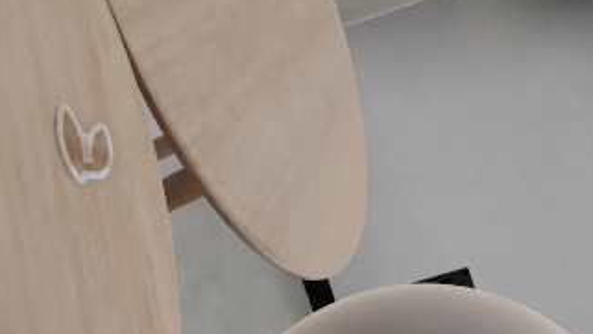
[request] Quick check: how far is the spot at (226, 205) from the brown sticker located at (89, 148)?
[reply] Looks like 21 cm.
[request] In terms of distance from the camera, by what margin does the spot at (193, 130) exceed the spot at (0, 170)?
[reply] 25 cm farther.
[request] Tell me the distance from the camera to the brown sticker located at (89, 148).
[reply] Roughly 54 cm from the viewpoint.
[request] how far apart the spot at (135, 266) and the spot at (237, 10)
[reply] Roughly 46 cm in a straight line.
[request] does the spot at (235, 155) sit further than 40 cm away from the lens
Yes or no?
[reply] yes
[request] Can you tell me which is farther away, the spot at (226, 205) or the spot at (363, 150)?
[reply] The spot at (363, 150), it's more distant.
